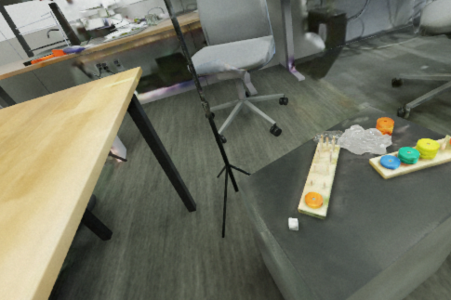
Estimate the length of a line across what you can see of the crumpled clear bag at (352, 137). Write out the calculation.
Physical size ≈ 7.0 cm
Edges: (350, 151), (355, 125)
Size in pixels = √((355 − 350)² + (151 − 125)²) = 26 px
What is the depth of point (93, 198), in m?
1.299
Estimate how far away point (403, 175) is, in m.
0.473
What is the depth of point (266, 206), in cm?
49.4
